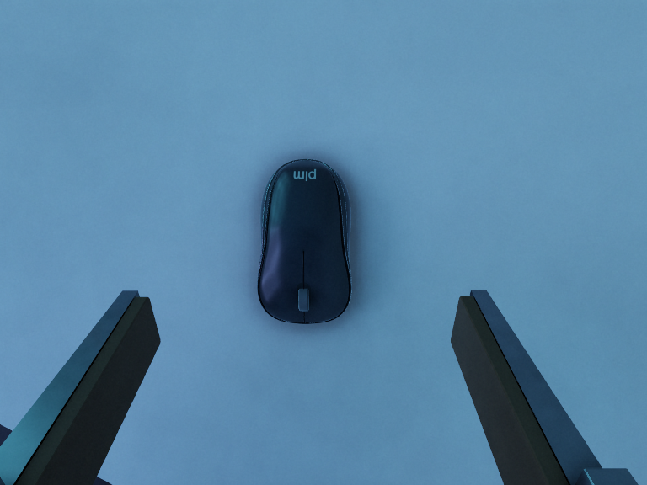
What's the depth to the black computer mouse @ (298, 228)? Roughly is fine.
Approximately 9 in.
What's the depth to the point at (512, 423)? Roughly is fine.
Approximately 3 in.
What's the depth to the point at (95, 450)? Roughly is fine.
Approximately 3 in.
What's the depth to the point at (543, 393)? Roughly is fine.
Approximately 3 in.
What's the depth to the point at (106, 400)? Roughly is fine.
Approximately 3 in.
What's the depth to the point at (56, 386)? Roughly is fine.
Approximately 3 in.
